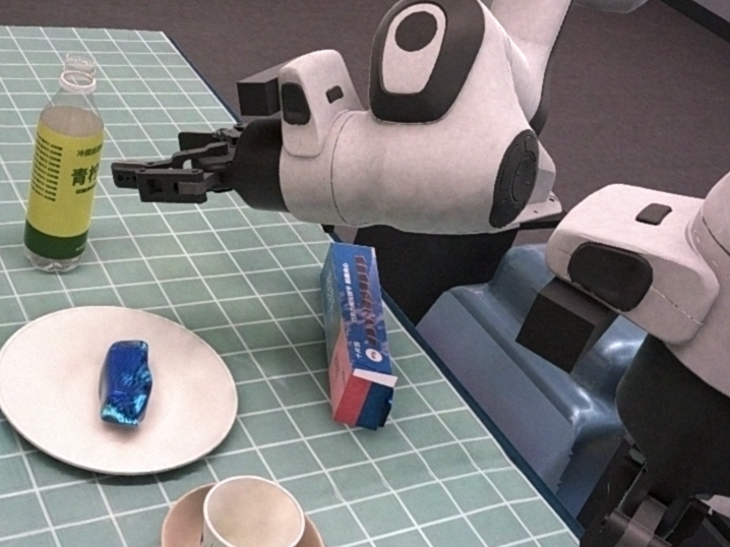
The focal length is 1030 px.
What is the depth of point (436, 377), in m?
1.013
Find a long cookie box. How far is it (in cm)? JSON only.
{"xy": [358, 281], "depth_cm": 102.4}
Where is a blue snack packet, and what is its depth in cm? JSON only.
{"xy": [124, 361], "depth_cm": 86.4}
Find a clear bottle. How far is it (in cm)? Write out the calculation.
Pixel: (76, 152)
Endpoints: (53, 270), (80, 51)
Span in pixels = √((80 − 53)² + (270 − 51)²) = 221 px
Actual span ≈ 21.1 cm
Distance = focal length × actual span / span in pixels = 1030 × 21.1 / 221 = 98.3 cm
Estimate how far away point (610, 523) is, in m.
0.394
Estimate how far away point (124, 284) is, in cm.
101.2
